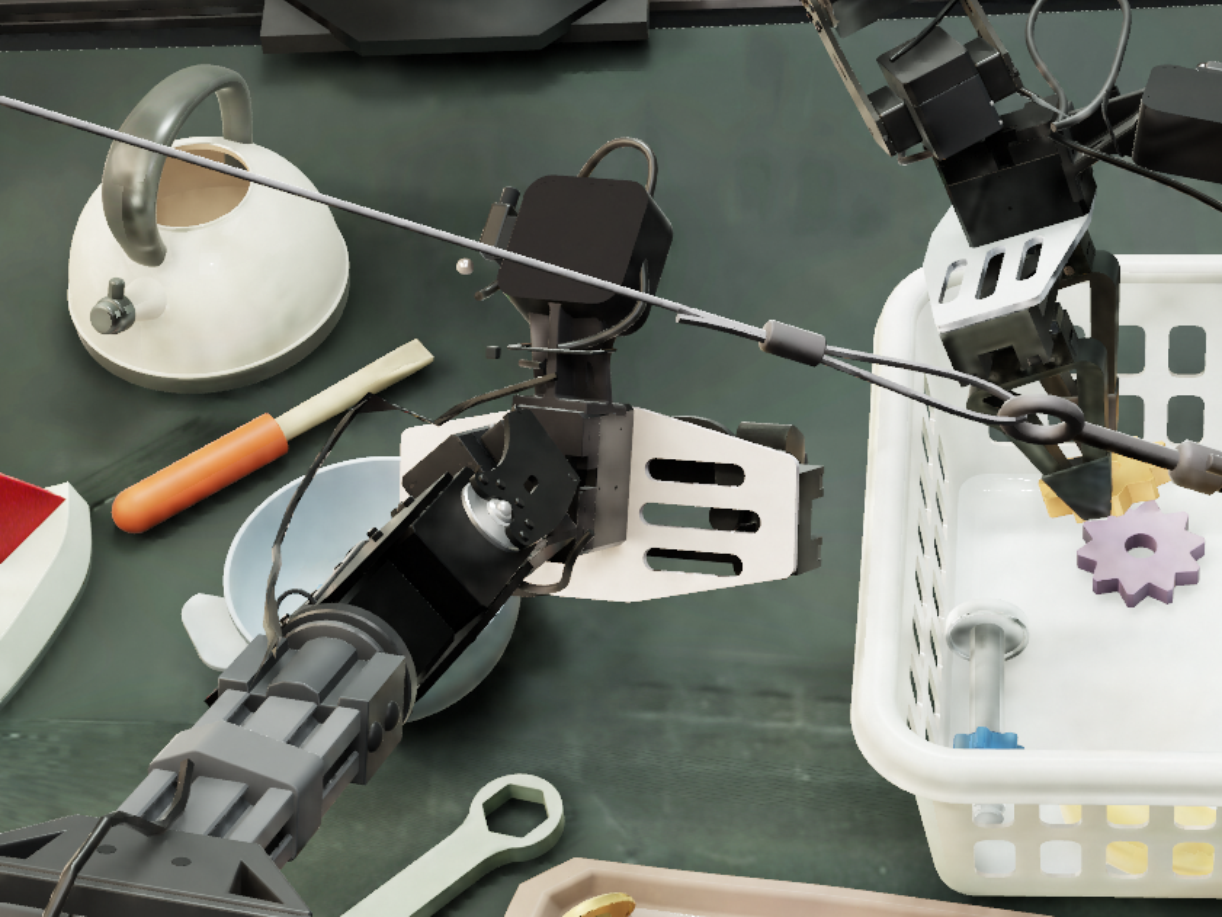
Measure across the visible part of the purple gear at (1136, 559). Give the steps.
Real span ≈ 5.0 cm
Edge pixels: (1094, 574), (1202, 537)
Span in the image = √((1202 − 1094)² + (574 − 537)²) = 114 px
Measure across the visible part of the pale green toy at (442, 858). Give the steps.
Real span ≈ 9.4 cm
Edge pixels: (348, 910), (559, 795)
Span in the image = √((559 − 348)² + (910 − 795)²) = 240 px
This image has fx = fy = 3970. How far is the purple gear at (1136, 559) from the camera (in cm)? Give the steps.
Distance = focal length × real span / span in the image = 3970 × 5.0 / 114 = 174.1 cm
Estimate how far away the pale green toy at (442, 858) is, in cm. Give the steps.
Distance = focal length × real span / span in the image = 3970 × 9.4 / 240 = 155.5 cm
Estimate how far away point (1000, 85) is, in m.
1.456
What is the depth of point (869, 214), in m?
1.823
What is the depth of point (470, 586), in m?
1.204
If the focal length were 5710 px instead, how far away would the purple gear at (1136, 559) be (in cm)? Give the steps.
Distance = focal length × real span / span in the image = 5710 × 5.0 / 114 = 250.4 cm
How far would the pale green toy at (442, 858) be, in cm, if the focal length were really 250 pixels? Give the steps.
Distance = focal length × real span / span in the image = 250 × 9.4 / 240 = 9.8 cm
